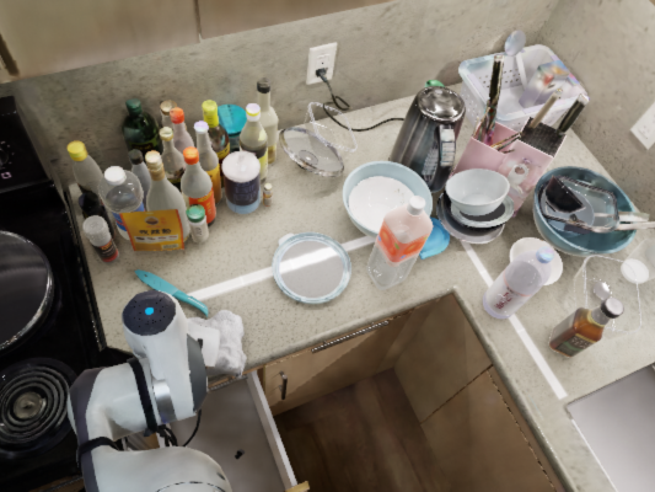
Between the brown bottle at pixel [565, 342] and point [359, 110], the nearer to the camera turns out to be the brown bottle at pixel [565, 342].
Between the cabinet door at pixel [479, 420] and the clear bottle at pixel [402, 246], the nearer to the camera turns out to be the clear bottle.
From the lens, the round lid at pixel [306, 277] is about 1.26 m away.
Between point [198, 203] and point [129, 49], the greater distance from the camera belongs to point [198, 203].
The actual distance between the brown bottle at pixel [565, 342] and the round lid at pixel [306, 277] is close to 0.60 m.
